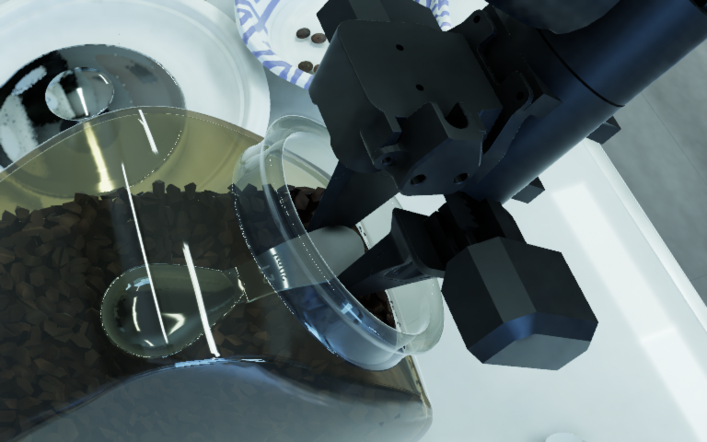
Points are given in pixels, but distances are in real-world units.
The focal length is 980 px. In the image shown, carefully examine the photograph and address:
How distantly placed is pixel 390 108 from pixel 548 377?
0.282m

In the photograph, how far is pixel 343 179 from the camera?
44.1 centimetres

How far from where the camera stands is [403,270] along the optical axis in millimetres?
427

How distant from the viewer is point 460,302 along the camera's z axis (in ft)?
1.188

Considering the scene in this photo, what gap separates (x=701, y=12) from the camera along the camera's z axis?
34.0 cm

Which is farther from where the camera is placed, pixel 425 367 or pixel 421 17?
pixel 425 367

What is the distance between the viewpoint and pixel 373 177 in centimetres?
44.4

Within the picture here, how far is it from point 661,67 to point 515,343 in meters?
0.114

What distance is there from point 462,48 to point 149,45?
0.366 meters

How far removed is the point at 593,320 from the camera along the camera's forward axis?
37.8 cm

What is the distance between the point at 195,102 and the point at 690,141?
4.334 feet

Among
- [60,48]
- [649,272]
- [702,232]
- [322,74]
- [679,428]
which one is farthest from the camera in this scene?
[702,232]

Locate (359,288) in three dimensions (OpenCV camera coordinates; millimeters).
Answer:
(3, 30, 439)

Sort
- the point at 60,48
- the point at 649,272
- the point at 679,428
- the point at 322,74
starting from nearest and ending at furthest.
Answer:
the point at 322,74
the point at 679,428
the point at 649,272
the point at 60,48

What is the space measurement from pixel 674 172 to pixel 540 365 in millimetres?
1442

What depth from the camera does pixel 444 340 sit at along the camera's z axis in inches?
22.69

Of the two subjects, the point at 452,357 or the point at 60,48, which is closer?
the point at 452,357

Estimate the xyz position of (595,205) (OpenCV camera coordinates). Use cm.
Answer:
(15.6, -1.0, 63.4)

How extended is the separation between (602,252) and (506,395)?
0.389 feet

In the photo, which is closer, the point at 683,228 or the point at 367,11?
the point at 367,11

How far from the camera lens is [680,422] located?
55.6 cm

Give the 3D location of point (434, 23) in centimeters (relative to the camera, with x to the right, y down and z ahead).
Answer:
(3.8, -9.3, 46.0)

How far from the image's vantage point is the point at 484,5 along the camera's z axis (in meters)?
0.727
